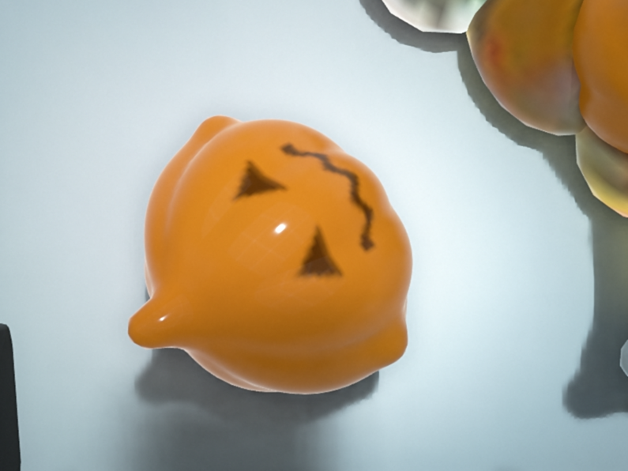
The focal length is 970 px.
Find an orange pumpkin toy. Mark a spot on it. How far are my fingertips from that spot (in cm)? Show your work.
Where the fingertips would meet: at (378, 404), depth ~ 7.6 cm
Orange pumpkin toy: at (295, 277), depth ~ 11.4 cm
Forward = object depth - fingertip depth = 11.4 - 7.6 = 3.8 cm
Right of the fingertips ~ -0.4 cm
Down from the fingertips ~ -0.8 cm
Distance = sqrt(forward**2 + right**2 + down**2) = sqrt(3.8**2 + (-0.4)**2 + (-0.8)**2) = 3.9 cm
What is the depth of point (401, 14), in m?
0.150
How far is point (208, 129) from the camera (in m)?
0.129
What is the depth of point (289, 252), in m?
0.113
